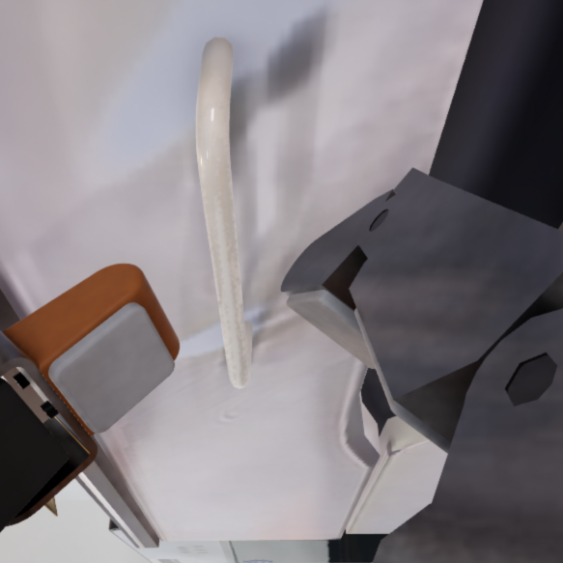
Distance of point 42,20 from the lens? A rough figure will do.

Around 11 cm

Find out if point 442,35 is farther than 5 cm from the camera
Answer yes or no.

Yes

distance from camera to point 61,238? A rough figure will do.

Around 16 cm

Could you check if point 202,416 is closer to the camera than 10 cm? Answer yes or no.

No

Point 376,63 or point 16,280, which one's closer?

Point 376,63

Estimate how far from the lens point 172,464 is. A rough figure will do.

Around 31 cm

